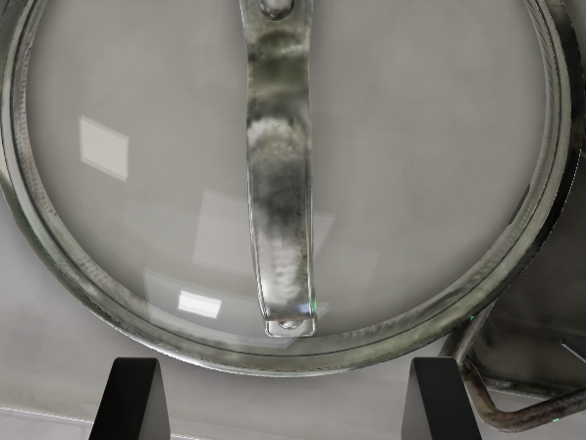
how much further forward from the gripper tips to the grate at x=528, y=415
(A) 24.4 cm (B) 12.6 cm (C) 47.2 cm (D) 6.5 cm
D
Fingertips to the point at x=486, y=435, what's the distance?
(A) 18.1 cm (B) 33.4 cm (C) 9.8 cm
A
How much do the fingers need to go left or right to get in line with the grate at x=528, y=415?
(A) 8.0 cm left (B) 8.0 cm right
B
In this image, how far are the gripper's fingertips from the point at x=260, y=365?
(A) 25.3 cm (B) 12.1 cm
B
